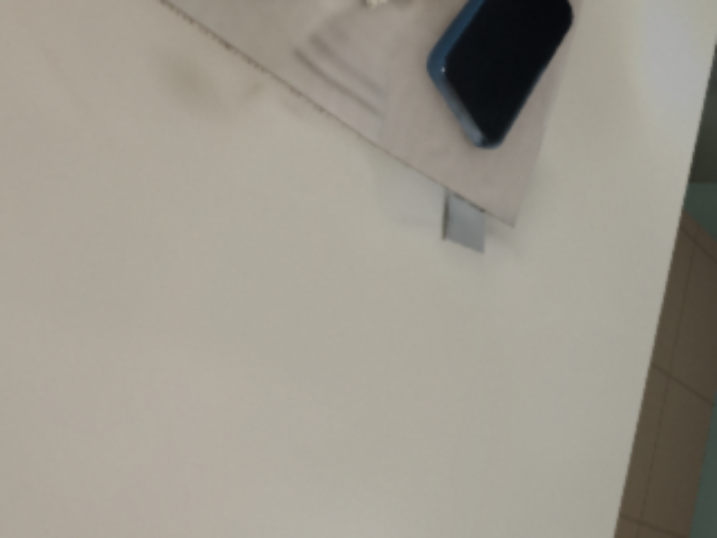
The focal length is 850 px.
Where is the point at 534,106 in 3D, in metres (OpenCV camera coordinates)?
(0.129, -0.120, 0.613)

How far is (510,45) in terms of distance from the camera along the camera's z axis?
1.861ft

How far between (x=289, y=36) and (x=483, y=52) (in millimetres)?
152

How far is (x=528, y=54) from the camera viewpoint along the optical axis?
1.906ft

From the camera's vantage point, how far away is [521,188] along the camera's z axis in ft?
1.985

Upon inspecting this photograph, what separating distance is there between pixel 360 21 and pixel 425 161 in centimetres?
9.7

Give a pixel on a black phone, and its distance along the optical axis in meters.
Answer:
[472,74], 0.541 meters

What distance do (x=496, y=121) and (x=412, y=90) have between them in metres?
0.071

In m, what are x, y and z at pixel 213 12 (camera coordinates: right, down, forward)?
(-0.071, -0.127, 0.422)

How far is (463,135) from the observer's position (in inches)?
21.93

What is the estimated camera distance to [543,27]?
59.3 cm

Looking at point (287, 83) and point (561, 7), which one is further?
point (561, 7)

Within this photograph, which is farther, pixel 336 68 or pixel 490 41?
pixel 490 41

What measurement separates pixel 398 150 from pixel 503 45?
0.117 meters

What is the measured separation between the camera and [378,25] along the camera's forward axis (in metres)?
0.499

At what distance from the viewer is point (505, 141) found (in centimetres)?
58.9

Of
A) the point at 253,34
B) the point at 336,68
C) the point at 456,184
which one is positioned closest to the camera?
the point at 253,34

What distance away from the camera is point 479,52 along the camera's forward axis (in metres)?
0.545
